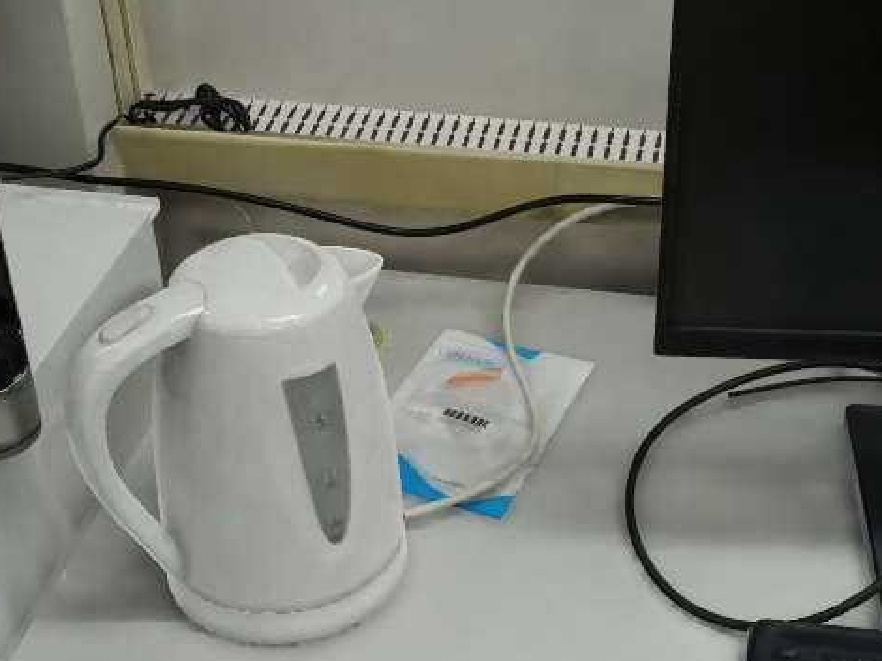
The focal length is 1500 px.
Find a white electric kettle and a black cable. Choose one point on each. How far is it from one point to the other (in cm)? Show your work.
White electric kettle: pixel (297, 333), depth: about 85.3 cm
Black cable: pixel (672, 598), depth: about 98.9 cm
Difference in the image plane: about 28.4 cm
Depth difference = 98.9 - 85.3 = 13.6 cm
Total distance = sqrt(difference in the image plane^2 + depth difference^2) = sqrt(28.4^2 + 13.6^2) = 31.5 cm
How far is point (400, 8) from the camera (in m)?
1.21
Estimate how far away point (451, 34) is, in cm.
122.0
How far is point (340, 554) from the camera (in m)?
0.93
